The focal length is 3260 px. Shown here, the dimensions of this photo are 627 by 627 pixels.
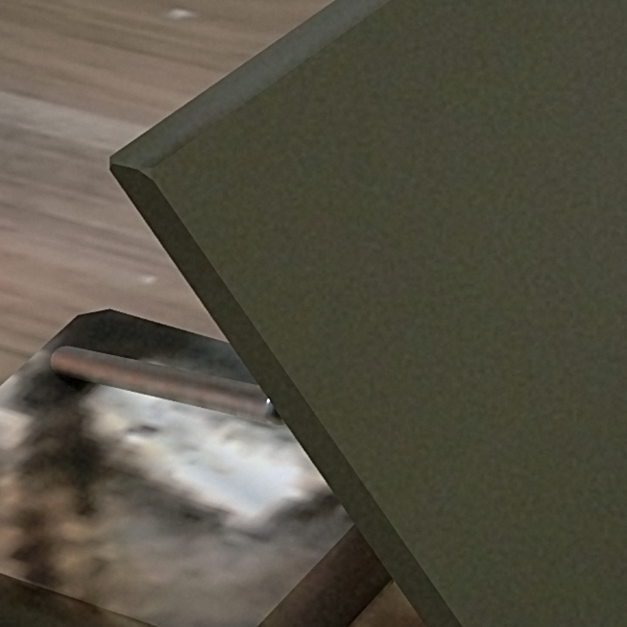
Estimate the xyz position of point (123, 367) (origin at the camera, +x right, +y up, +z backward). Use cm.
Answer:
(-3.0, -0.8, -51.3)

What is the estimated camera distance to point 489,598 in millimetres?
320

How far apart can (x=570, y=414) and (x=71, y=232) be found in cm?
29.4

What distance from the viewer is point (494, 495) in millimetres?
325

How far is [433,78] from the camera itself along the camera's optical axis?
33.8 centimetres

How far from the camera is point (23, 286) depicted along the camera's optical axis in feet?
1.980

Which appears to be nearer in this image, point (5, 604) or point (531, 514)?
point (531, 514)

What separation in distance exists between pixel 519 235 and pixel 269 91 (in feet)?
0.107

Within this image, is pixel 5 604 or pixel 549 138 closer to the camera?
pixel 549 138

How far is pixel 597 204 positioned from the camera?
0.346 m

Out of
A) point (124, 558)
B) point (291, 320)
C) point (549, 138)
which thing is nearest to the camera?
point (291, 320)

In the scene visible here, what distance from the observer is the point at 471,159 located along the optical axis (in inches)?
13.28

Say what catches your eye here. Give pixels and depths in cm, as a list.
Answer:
- rectangular block (164, 466): 52.2 cm

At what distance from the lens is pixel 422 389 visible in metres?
0.323

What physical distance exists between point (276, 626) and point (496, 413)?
6.66 inches

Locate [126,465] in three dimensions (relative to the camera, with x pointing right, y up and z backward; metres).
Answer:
(-0.030, -0.024, -0.522)

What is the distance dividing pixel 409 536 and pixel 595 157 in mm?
54

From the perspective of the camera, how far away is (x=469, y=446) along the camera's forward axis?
32.5cm
